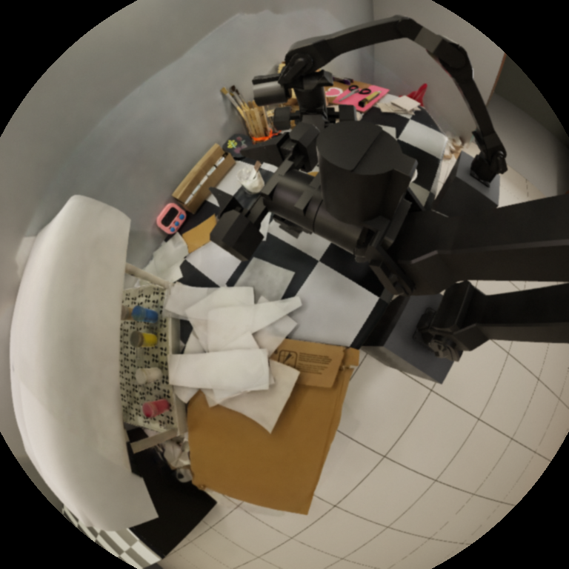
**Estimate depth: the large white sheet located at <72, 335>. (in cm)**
roughly 16.2 cm

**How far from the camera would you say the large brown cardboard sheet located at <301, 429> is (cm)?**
roughly 31.9 cm

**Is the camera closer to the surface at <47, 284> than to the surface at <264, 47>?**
yes

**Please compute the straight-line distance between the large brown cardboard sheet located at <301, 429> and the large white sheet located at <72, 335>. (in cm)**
roughly 36.4 cm

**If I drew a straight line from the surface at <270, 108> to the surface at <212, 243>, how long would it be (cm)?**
roughly 46.8 cm

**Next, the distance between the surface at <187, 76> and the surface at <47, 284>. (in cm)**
roughly 46.1 cm

